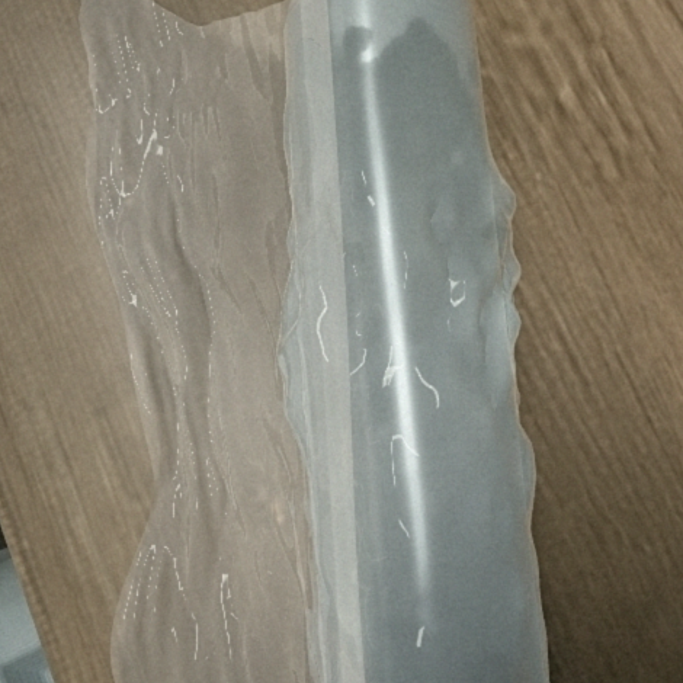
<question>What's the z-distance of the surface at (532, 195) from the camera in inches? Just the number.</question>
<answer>6.6</answer>
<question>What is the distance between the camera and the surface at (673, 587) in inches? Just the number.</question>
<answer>6.0</answer>
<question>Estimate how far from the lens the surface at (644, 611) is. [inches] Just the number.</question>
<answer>5.9</answer>
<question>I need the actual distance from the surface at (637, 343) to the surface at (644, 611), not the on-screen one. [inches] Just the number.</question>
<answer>2.4</answer>
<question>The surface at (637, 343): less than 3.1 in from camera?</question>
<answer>Nope.</answer>
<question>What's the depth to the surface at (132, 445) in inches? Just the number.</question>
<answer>6.5</answer>
